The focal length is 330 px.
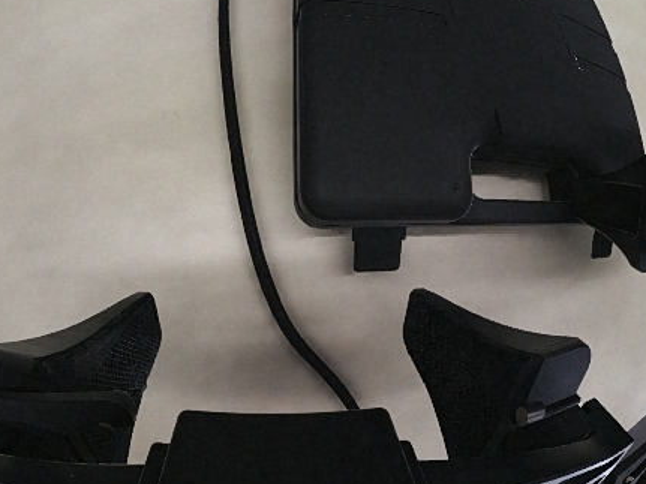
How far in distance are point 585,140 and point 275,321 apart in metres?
0.22

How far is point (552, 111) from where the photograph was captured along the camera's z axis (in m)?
0.15

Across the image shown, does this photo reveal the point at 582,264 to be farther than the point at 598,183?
Yes

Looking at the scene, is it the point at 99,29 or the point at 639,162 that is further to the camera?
the point at 99,29

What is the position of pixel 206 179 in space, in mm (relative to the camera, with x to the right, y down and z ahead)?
(-70, -37, 186)

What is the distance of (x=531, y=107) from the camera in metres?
0.15

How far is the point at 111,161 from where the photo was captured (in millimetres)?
179

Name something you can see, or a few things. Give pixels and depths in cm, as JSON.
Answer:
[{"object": "black cord", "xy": [309, 357], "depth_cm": 18.2}, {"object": "black case", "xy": [465, 77], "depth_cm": 14.3}]

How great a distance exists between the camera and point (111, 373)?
0.07 metres

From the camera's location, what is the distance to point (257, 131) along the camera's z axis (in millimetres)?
190

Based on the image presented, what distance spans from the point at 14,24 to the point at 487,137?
0.41 metres

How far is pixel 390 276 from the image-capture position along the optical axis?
0.645 ft

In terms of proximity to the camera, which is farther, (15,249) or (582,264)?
(582,264)

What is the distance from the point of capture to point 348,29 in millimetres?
137

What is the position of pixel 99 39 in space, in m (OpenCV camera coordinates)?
(-0.169, -0.155, 0.178)

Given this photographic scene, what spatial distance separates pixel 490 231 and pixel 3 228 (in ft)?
1.17

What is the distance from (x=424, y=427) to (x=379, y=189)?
0.17m

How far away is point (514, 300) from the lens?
0.21 metres
